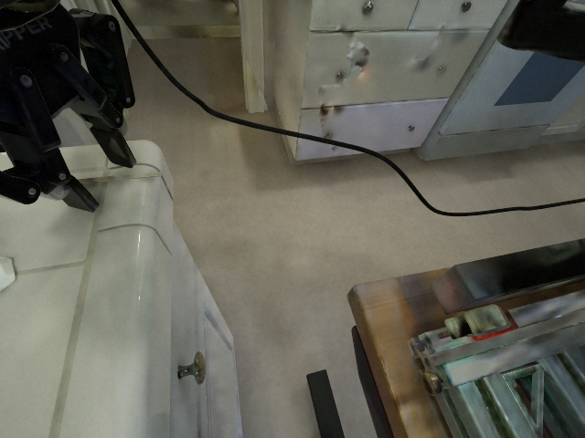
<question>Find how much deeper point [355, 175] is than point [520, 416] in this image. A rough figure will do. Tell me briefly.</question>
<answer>by 1.4 m</answer>
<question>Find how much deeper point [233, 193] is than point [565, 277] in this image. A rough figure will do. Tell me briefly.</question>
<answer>by 1.2 m</answer>
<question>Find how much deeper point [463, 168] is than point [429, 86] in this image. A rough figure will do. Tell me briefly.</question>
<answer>by 0.4 m</answer>
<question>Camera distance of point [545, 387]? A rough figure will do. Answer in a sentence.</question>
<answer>It's about 0.2 m away.</answer>
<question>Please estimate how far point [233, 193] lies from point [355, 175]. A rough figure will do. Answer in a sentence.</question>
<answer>That's roughly 0.7 m.</answer>
